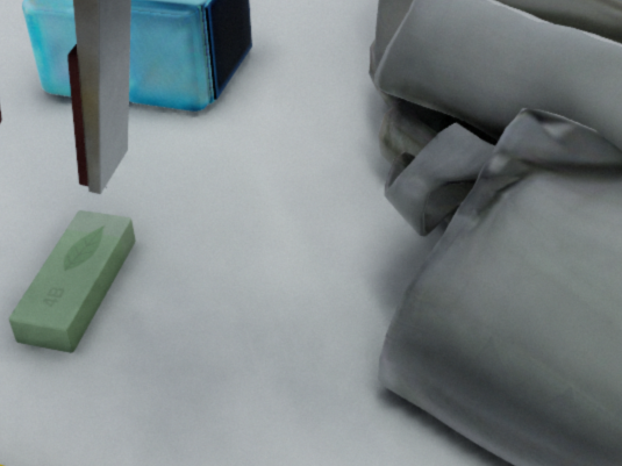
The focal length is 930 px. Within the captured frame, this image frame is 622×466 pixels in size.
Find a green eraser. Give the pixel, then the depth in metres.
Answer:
(91, 246), 0.305 metres

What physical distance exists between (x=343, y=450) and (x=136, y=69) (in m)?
0.19

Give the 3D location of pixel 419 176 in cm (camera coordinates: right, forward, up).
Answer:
(2.9, 25.6, 1.5)

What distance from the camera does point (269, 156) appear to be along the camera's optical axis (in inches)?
14.21

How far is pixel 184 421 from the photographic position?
26.5 centimetres

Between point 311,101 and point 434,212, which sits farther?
point 311,101

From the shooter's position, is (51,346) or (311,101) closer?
(51,346)

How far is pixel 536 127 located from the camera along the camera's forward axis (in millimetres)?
250

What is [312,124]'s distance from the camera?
1.234 ft

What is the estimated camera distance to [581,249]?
23.2 centimetres

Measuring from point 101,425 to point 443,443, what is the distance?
3.80 inches

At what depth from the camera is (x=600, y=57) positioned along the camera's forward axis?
10.52 inches

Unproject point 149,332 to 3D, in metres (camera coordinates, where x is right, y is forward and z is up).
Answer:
(-0.051, 0.291, -0.032)

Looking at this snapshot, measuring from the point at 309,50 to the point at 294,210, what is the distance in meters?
0.11

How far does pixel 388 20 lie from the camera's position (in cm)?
36.3

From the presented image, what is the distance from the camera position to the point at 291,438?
0.26 meters

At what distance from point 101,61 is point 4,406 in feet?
0.36

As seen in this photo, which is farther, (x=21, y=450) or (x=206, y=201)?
(x=206, y=201)
